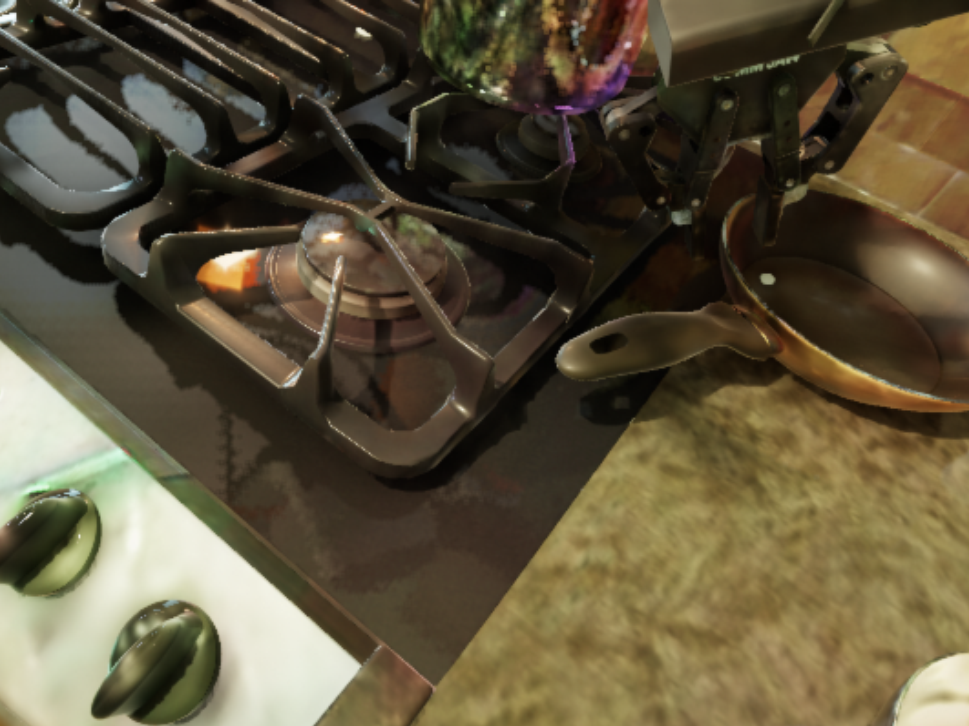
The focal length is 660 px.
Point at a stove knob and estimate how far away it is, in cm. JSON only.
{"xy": [157, 659], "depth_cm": 24.6}
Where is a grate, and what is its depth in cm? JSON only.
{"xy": [316, 393], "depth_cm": 29.5}
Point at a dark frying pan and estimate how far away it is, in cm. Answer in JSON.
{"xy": [895, 294], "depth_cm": 48.3}
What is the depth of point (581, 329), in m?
0.409
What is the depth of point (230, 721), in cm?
26.2
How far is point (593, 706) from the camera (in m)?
0.268
